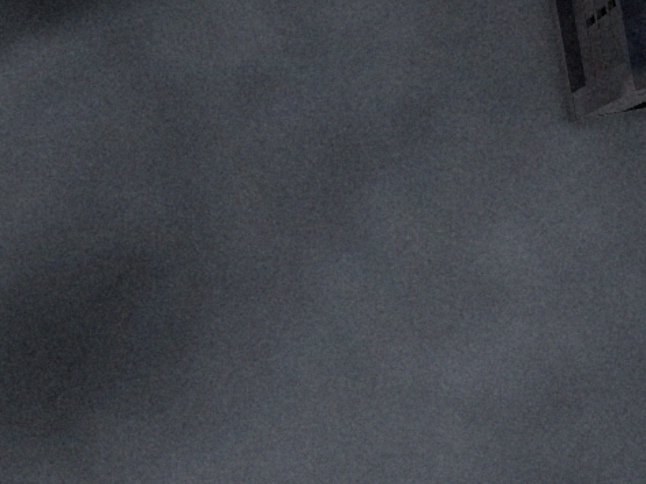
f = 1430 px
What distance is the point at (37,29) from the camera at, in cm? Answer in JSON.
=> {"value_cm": 109.8}
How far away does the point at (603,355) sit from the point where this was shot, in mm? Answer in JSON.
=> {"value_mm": 1101}
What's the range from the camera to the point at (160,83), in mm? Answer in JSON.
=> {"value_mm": 1098}
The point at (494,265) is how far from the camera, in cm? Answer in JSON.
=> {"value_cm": 110.1}
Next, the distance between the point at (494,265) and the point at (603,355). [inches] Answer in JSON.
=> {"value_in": 4.3}
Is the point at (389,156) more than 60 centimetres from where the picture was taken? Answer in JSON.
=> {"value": true}
